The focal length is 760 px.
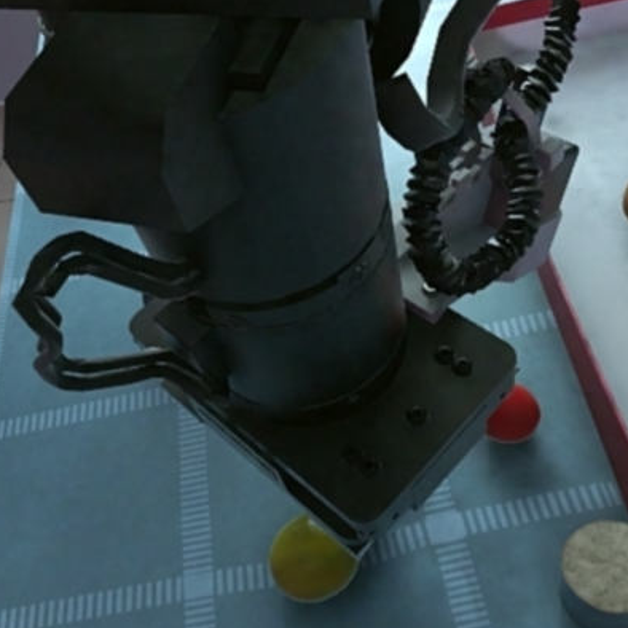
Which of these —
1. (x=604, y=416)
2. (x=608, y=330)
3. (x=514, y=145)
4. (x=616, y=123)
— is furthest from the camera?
(x=616, y=123)

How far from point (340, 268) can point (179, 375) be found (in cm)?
5.2

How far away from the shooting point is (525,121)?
22.1cm

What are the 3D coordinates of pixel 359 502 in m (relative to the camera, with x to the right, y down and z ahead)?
(0.011, 0.047, 0.189)

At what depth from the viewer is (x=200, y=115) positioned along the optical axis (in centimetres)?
11.6

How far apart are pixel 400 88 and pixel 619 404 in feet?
0.664

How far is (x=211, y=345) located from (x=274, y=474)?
0.053 metres

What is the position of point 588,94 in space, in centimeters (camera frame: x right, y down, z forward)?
(15.5, -12.3, 43.5)

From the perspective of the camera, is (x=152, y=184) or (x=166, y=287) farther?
(x=166, y=287)

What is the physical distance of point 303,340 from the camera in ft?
0.565

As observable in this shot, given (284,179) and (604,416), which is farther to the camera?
(604,416)

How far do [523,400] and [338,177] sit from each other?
0.190 meters

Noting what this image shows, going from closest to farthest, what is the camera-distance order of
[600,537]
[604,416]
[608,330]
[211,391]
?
[211,391] < [600,537] < [604,416] < [608,330]

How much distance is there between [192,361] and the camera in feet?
0.587

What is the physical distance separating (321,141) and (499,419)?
7.81 inches

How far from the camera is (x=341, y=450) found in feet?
0.647

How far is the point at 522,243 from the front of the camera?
0.212 m

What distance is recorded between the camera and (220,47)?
0.119m

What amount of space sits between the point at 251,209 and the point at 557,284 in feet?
0.730

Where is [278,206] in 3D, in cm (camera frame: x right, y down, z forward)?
(-0.7, -1.9, 13.9)

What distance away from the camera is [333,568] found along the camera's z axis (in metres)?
0.276

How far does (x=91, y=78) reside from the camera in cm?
11.5

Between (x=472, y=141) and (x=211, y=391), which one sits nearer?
(x=211, y=391)
